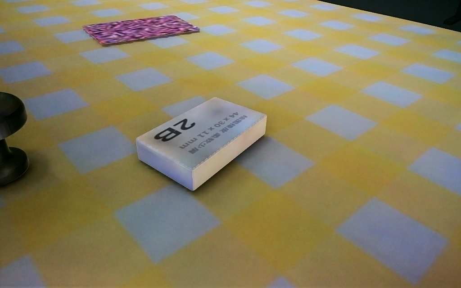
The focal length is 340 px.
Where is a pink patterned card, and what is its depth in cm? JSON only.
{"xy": [136, 28], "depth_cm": 30.0}
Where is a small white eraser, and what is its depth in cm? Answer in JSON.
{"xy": [182, 158], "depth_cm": 13.0}
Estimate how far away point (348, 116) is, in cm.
18.6
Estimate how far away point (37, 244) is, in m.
0.109
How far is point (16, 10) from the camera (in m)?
0.343
